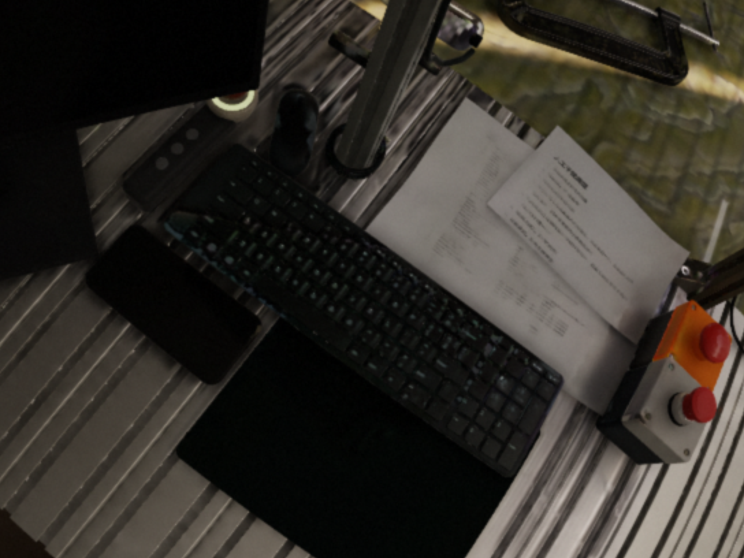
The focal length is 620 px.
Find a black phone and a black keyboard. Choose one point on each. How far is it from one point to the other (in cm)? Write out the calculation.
Black phone: pixel (157, 289), depth ≈ 52.6 cm
Black keyboard: pixel (458, 380), depth ≈ 52.2 cm
Offset in the image plane ≈ 27.3 cm
Depth offset = 52.6 − 52.2 = 0.4 cm
Distance = √(offset in the image plane² + depth offset²) = √(27.3² + 0.4²) = 27.3 cm
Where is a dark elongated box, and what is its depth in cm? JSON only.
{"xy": [177, 160], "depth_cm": 54.8}
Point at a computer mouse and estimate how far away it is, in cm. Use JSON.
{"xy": [298, 153], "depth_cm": 56.8}
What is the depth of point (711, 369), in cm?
49.8
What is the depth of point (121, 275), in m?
0.526
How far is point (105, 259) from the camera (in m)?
0.530
